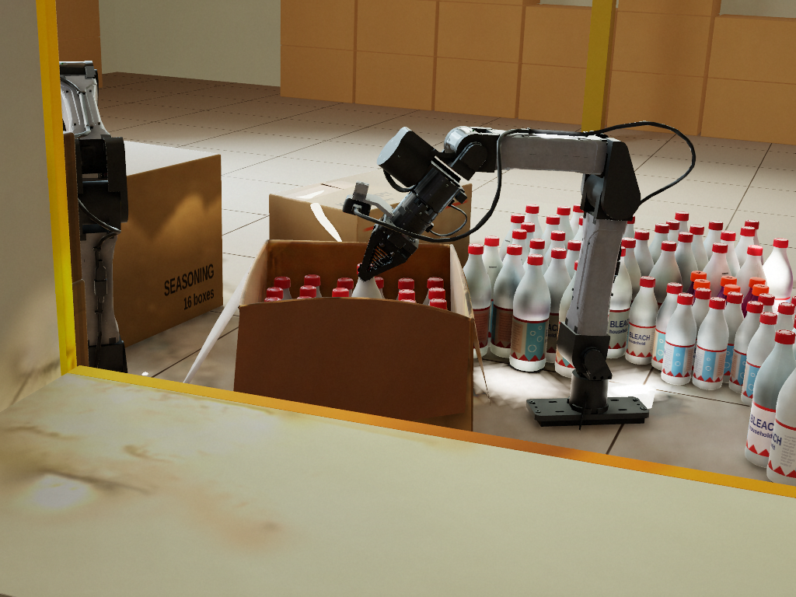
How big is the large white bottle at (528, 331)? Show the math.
True span ≈ 19.8 cm
Endpoints: (525, 370), (535, 265)
Span in the image = √((535 − 525)² + (370 − 265)²) = 105 px
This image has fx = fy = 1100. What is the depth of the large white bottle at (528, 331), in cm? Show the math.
Depth = focal length × true span / span in the image = 1100 × 19.8 / 105 = 207.4 cm
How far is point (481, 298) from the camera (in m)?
2.068
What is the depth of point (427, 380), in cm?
156.6
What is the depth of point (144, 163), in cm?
213.0
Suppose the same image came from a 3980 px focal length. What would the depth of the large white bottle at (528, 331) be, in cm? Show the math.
Depth = focal length × true span / span in the image = 3980 × 19.8 / 105 = 750.5 cm
